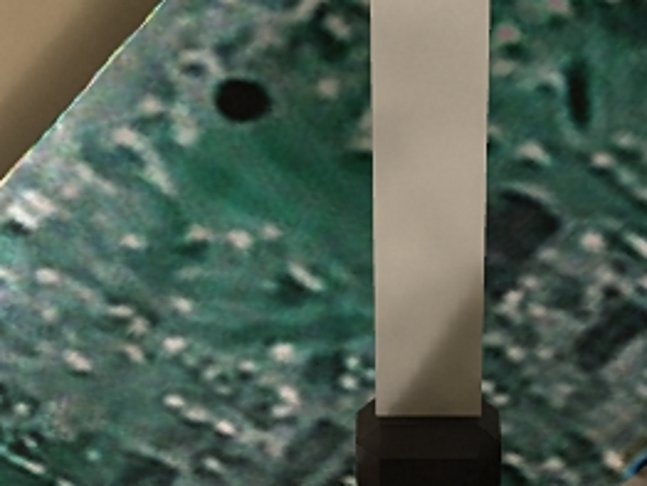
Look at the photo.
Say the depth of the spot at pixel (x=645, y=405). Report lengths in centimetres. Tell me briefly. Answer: Approximately 19.2 centimetres.
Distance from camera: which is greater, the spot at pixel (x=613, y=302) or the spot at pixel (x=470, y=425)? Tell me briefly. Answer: It would be the spot at pixel (x=613, y=302).
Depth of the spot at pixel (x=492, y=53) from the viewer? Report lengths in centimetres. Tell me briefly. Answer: The depth is 16.8 centimetres.
